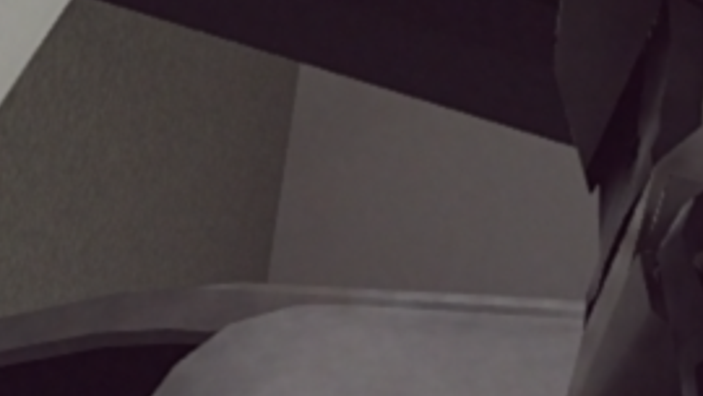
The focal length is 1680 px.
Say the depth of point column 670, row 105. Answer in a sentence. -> I'd estimate 3.9 inches.
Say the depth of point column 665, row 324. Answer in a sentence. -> I'd estimate 3.4 inches.
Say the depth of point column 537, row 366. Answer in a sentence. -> I'd estimate 11.4 inches.
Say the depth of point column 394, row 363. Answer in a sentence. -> I'd estimate 11.5 inches.
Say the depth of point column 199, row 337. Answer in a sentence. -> I'd estimate 15.2 inches.
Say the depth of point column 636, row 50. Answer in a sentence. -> I'd estimate 4.1 inches.
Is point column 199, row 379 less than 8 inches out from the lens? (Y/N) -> N
